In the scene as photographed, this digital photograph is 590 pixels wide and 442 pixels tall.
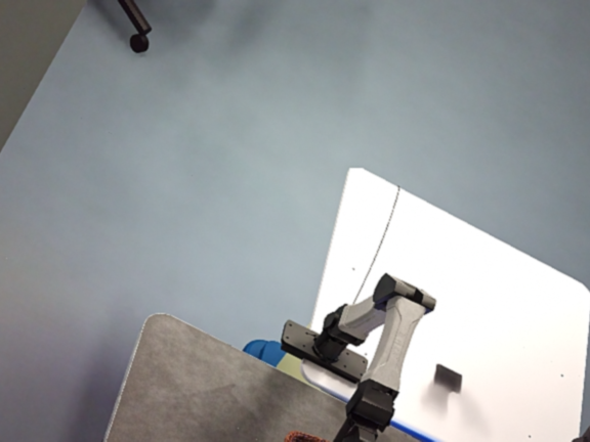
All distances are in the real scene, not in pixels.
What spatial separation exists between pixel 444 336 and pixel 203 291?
1.050 m

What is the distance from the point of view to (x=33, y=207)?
5.308 metres

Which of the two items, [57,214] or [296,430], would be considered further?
[57,214]

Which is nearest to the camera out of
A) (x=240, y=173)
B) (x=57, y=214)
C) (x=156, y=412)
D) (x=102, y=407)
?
(x=156, y=412)

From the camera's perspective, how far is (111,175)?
5538 mm

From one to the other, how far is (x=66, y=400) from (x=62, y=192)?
2.319 ft

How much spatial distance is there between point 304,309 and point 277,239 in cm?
24.8

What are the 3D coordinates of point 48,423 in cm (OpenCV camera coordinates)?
(-58.9, 48.4, 484.2)

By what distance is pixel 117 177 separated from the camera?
554.4 cm

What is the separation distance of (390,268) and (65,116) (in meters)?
1.383

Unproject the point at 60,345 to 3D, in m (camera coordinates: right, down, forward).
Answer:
(-0.581, 0.309, 5.029)

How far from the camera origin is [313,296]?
561.0 cm

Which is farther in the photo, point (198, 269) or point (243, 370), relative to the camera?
point (198, 269)

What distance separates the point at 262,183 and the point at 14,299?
1028mm

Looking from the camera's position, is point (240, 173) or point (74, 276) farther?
point (240, 173)

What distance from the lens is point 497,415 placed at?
4449mm

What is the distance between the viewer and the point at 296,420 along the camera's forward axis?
4.147m

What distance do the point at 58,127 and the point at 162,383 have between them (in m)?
1.684

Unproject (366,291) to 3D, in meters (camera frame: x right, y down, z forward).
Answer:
(0.159, 0.157, 4.508)

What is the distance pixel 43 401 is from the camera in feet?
16.007

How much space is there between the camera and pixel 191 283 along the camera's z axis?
540.3 cm

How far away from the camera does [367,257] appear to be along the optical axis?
4584mm

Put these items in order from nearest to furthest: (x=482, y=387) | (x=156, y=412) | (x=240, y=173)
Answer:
(x=156, y=412) → (x=482, y=387) → (x=240, y=173)
